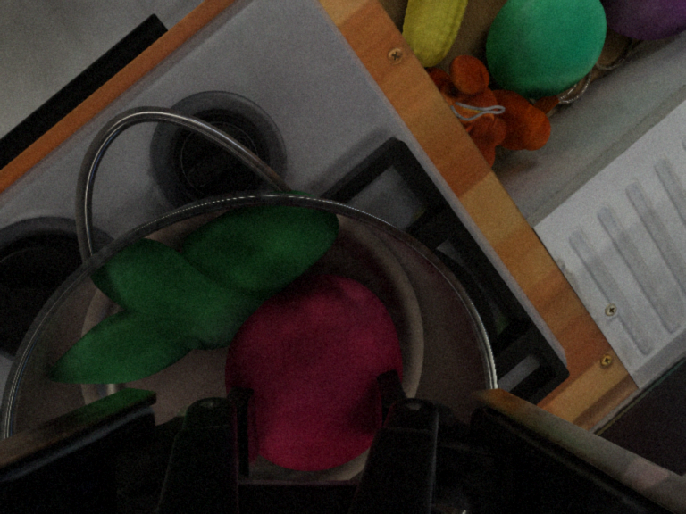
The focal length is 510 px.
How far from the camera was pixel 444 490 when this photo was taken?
0.12 metres

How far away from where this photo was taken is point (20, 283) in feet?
0.57

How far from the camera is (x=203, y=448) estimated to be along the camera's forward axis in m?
0.09

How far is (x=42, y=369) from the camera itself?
135 mm

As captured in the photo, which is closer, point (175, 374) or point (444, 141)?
point (175, 374)

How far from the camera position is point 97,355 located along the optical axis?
13.8cm

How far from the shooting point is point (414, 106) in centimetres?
22.1

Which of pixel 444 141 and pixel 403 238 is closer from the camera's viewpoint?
pixel 403 238

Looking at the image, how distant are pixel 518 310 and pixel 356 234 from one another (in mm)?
86

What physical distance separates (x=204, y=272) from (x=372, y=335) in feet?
0.17

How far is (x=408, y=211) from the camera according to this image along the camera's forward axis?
0.705 ft

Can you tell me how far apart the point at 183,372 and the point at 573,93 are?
0.30m

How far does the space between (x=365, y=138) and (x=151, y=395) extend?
0.13m

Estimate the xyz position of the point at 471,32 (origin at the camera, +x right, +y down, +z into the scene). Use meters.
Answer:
(0.077, -0.136, 0.309)

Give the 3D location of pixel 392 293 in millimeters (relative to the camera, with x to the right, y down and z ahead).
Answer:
(19, 14, 197)

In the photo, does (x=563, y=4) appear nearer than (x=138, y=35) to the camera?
No

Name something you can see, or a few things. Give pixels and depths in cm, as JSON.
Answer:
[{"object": "magenta toy", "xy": [273, 339], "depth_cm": 14.1}]

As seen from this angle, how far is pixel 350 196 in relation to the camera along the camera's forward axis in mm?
198
